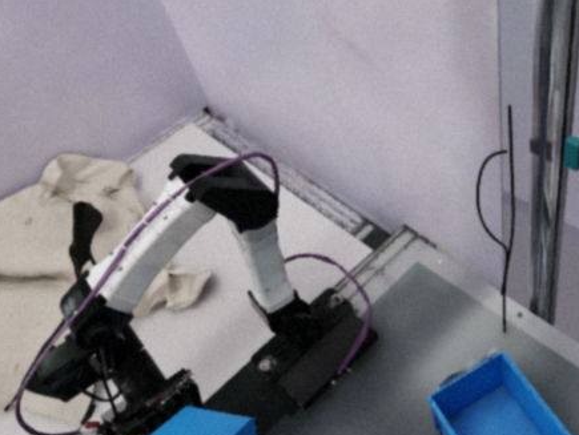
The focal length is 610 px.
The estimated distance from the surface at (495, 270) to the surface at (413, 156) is 26.4 cm.
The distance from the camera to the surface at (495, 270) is 108.7 cm.
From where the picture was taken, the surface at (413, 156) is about 105.4 cm away.
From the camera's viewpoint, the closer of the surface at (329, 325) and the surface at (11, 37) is the surface at (329, 325).
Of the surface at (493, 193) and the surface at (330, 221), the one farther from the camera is the surface at (330, 221).
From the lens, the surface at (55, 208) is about 151.2 cm away.
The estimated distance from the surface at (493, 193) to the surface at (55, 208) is 103.5 cm.
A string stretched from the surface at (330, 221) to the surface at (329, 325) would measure 27.6 cm.
